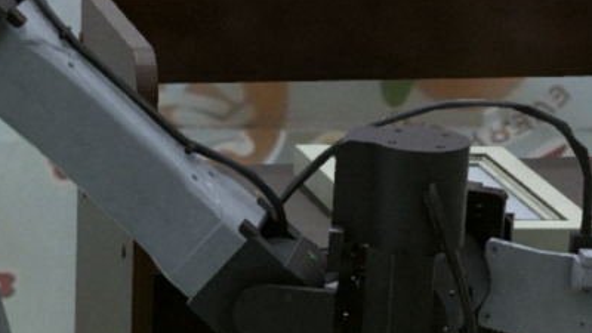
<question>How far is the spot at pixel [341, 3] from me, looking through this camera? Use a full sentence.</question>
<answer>The camera depth at the spot at pixel [341, 3] is 2.09 m.</answer>
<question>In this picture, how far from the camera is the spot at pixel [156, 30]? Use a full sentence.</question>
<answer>The distance between the camera and the spot at pixel [156, 30] comes out to 2.07 m.</answer>
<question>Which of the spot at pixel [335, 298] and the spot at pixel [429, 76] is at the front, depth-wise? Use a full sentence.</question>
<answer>The nearer to the camera, of the spot at pixel [335, 298] and the spot at pixel [429, 76], is the spot at pixel [335, 298].</answer>
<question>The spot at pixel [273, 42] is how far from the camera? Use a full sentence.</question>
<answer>The range from the camera to the spot at pixel [273, 42] is 2.09 m.</answer>
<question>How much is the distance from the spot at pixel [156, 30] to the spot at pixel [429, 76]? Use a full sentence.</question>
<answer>The spot at pixel [429, 76] lies at a distance from the spot at pixel [156, 30] of about 0.19 m.</answer>
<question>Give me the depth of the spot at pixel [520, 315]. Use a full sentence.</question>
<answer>The spot at pixel [520, 315] is at a depth of 1.83 m.</answer>
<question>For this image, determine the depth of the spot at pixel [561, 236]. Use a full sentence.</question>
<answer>The picture puts the spot at pixel [561, 236] at a depth of 1.92 m.</answer>
